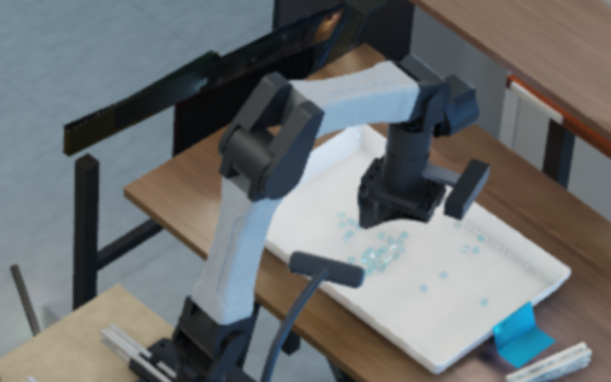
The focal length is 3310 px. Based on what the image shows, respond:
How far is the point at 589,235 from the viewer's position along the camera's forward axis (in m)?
4.350

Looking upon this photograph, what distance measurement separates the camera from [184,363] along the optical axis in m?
4.145

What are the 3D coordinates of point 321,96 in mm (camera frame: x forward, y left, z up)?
(3971, -20, 114)

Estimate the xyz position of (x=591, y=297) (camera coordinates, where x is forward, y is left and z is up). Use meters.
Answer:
(4.266, -0.368, -0.138)

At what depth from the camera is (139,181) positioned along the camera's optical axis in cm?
437.4

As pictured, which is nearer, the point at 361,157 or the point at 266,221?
the point at 266,221

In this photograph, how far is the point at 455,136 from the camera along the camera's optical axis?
14.680ft

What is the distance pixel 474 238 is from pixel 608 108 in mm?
253

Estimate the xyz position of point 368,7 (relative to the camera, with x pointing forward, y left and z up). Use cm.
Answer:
(452.7, -8.7, 25.1)

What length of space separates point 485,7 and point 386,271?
1.483ft

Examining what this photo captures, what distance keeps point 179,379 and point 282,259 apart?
0.232 meters

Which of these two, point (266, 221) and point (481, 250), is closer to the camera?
point (266, 221)

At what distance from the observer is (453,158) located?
4.442 meters

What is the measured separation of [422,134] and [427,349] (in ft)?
0.898

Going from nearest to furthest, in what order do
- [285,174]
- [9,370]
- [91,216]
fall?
[285,174] < [9,370] < [91,216]

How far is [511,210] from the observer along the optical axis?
437.5cm

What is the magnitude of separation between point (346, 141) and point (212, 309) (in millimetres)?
435

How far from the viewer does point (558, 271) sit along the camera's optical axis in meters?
4.265

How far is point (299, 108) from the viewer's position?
393.3cm

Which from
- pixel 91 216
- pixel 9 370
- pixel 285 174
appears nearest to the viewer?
pixel 285 174

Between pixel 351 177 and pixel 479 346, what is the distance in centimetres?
33.8

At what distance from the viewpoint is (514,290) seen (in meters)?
4.264
